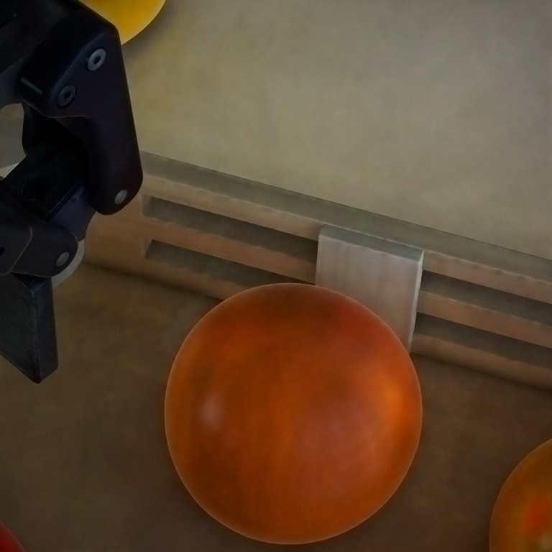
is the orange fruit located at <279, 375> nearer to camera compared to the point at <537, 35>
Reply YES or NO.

YES

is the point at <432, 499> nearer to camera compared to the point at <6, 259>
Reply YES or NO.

NO

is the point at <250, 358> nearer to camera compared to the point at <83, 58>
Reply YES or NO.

NO

